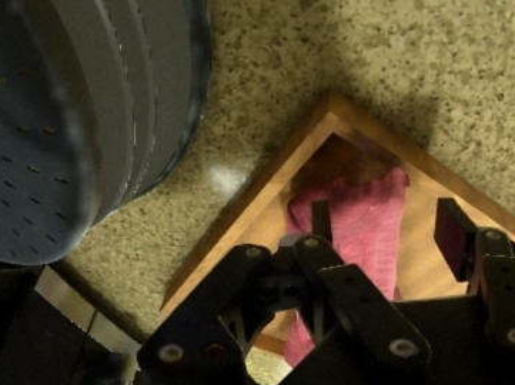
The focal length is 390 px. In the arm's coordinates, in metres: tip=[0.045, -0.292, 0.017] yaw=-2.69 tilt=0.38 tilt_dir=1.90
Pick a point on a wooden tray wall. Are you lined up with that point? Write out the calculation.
Wooden tray wall: at (258, 188)
Where the gripper would land: (379, 202)
Offset right in the image: about -0.062 m
Offset up in the image: about -0.019 m (measured in the arm's xy plane; from this camera angle, the point appears above the landing spot)
Image right, in the arm's axes = (cos(yaw), sin(yaw)) = (cos(-2.69), sin(-2.69)) = (-0.900, -0.436)
Image up, in the arm's axes = (-sin(yaw), cos(yaw)) = (0.436, -0.900)
Move = offset right * image right + offset up * image up = -0.062 * (-0.900, -0.436) + (-0.019) * (0.436, -0.900) = (0.048, 0.044) m
New position = tip + move = (0.045, -0.292) + (0.048, 0.044) = (0.093, -0.248) m
Length of the move = sqrt(0.048^2 + 0.044^2) = 0.065 m
Lined up (within 0.02 m)? 0.065 >= 0.02, so no
